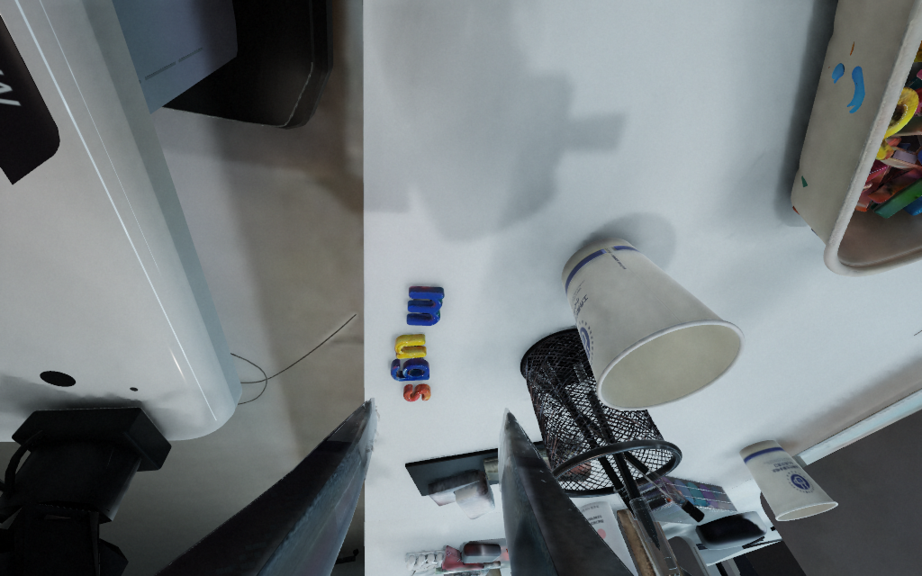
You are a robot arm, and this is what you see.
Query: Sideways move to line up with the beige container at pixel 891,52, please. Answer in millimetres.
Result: It's 164 millimetres to the right.
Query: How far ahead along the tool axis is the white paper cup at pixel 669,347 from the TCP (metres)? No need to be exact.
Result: 0.10 metres more.
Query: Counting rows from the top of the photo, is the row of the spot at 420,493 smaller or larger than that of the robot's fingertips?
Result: The row number is larger for the spot at 420,493.
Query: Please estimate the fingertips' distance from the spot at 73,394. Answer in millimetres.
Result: I'd put it at 323 millimetres.
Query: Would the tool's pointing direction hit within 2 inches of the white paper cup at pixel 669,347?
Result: No
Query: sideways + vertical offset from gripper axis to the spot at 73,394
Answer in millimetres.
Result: In the gripper's frame, pointing the fingers straight at the spot at 73,394 calls for a shift of 289 millimetres to the left and 96 millimetres down.
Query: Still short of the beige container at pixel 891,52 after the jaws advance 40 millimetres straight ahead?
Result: Yes
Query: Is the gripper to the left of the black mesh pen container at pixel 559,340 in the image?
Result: Yes
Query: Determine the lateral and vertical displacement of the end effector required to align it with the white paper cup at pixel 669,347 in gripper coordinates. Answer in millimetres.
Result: Shift 131 millimetres to the right and 37 millimetres down.
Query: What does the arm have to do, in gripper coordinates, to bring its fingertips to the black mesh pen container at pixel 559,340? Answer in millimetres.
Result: The hand-frame displacement from the fingertips to the black mesh pen container at pixel 559,340 is 80 millimetres to the right, 68 millimetres down and 151 millimetres forward.
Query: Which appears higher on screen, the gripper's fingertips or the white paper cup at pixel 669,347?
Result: In the picture, the white paper cup at pixel 669,347 appears higher than the gripper's fingertips.
